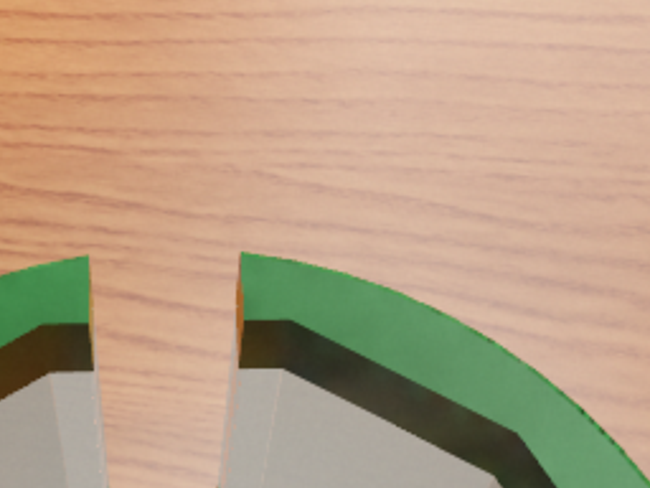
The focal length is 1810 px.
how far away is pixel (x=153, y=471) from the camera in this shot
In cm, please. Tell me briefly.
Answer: Roughly 41.6 centimeters.
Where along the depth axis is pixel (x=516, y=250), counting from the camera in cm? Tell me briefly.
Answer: 44.6 centimeters.
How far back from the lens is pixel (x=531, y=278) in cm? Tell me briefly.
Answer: Looks like 44.3 centimeters.
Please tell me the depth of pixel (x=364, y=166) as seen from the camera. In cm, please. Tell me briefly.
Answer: That's 45.1 centimeters.
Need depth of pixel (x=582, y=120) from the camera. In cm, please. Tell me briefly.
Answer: The depth is 46.1 centimeters.
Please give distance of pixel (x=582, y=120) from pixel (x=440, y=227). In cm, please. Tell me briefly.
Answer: I get 4.7 centimeters.
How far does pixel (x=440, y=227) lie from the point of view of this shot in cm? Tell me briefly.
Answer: Pixel (x=440, y=227) sits about 44.6 centimeters away.
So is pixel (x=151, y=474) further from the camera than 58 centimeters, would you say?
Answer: nope
